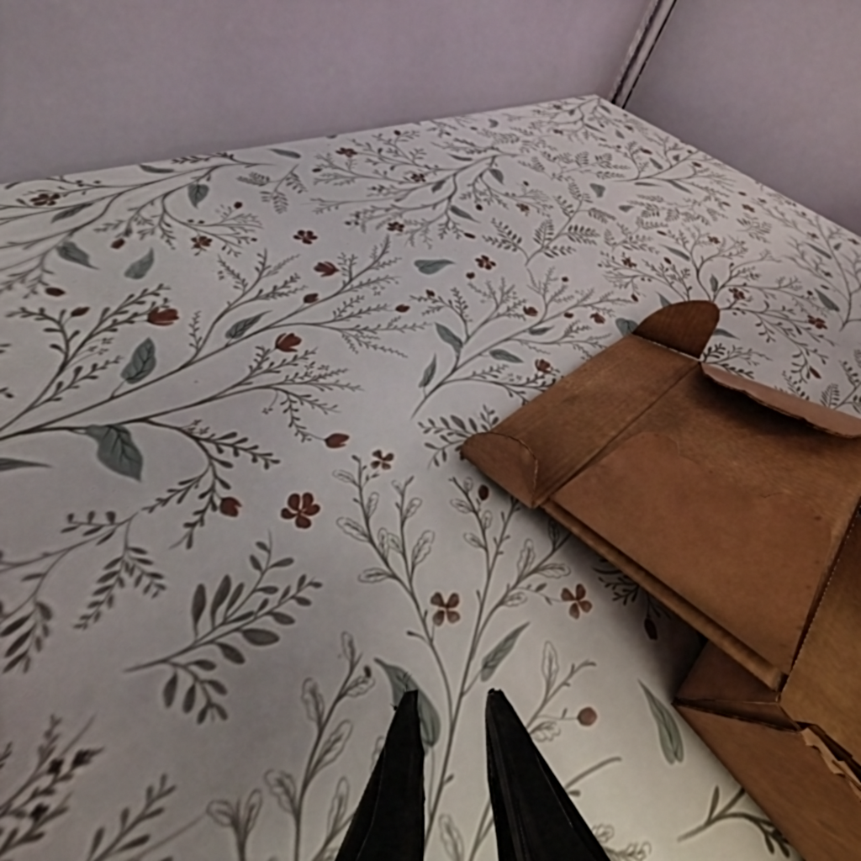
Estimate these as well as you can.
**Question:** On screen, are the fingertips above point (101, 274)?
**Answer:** No.

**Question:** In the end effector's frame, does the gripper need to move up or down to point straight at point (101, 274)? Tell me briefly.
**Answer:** Move the gripper up.

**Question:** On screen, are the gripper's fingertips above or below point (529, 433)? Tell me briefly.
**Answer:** In the image, the gripper's fingertips are below point (529, 433).

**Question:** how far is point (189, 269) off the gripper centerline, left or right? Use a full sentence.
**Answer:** To be in line with point (189, 269), the fingertips should slide 166 millimeters to the left.

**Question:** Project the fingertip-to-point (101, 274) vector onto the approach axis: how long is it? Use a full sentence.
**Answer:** Point (101, 274) lies ahead of the gripper tips, along the gripper axis, by 162 millimeters.

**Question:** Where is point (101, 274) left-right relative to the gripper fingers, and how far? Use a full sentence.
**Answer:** Taken left-right from the claw, point (101, 274) is located 211 millimeters to the left.

